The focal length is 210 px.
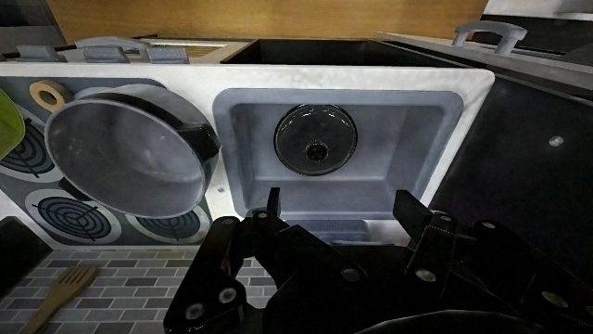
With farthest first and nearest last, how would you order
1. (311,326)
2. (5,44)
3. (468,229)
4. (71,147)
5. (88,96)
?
1. (5,44)
2. (71,147)
3. (88,96)
4. (468,229)
5. (311,326)

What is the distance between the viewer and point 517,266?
8.9cm

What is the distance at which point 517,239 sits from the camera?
3.86 inches

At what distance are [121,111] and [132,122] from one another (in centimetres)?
1.3

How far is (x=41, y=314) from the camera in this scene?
0.268m

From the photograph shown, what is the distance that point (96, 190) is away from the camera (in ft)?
0.673

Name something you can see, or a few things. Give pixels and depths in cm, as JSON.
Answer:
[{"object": "black lid", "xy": [301, 146], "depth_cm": 29.8}, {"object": "wooden utensil", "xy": [46, 103], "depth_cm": 19.8}, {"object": "appliance door", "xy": [558, 71], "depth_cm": 16.4}, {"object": "pot", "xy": [97, 141], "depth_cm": 21.2}, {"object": "wooden spatula", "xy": [63, 293], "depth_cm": 28.8}]

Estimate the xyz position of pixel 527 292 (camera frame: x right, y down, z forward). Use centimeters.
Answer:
(8.0, 4.4, 7.4)

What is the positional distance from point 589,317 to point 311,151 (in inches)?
9.55

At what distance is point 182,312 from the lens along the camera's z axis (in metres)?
0.063

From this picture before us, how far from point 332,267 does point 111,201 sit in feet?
0.784

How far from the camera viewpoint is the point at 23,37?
0.603m

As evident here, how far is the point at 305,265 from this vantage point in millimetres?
85

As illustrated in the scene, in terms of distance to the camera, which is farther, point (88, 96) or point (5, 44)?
point (5, 44)

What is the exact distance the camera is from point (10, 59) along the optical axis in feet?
0.928

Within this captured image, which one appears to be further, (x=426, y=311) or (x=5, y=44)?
(x=5, y=44)

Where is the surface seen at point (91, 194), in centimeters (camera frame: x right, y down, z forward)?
(-19.4, 2.6, 20.0)

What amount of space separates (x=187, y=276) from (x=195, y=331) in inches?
0.80
